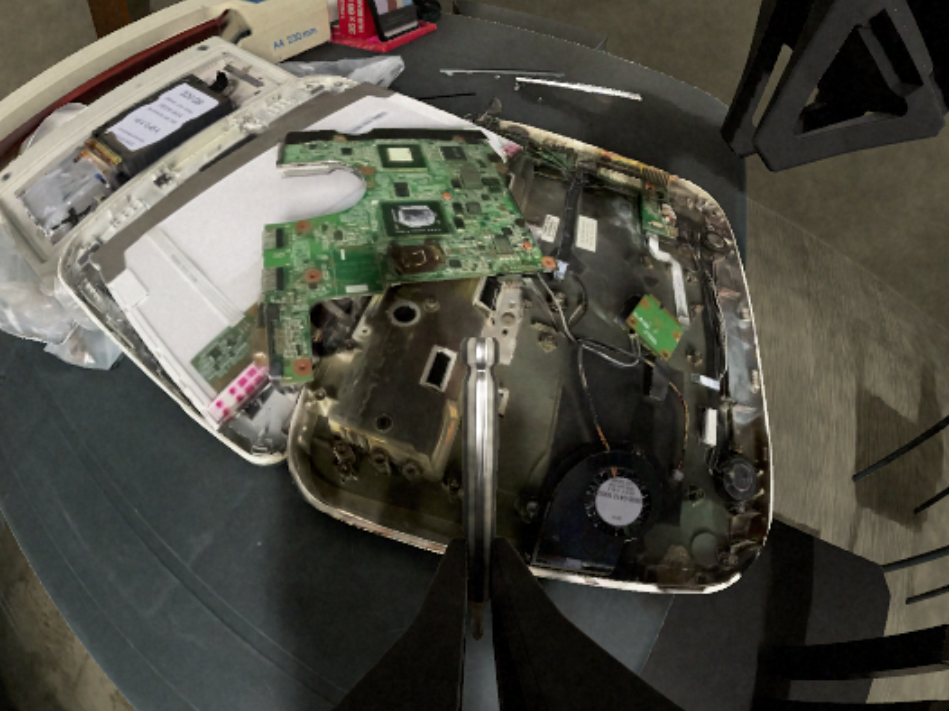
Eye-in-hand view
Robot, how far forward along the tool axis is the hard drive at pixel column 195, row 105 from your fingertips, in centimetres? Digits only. 24.1
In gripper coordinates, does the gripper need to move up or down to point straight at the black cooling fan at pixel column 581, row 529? down
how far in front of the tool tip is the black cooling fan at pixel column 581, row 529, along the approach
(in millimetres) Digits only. 50
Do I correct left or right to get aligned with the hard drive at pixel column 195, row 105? left
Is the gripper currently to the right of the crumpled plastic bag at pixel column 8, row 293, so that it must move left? Yes
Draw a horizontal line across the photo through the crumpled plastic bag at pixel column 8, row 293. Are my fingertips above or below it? Below
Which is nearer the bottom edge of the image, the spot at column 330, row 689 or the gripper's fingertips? The spot at column 330, row 689
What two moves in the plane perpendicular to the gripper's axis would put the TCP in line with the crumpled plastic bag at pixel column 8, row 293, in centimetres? 26.8 to the left, then 4.3 up
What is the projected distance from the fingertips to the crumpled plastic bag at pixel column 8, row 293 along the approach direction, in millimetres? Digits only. 86
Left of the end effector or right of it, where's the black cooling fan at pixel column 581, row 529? right
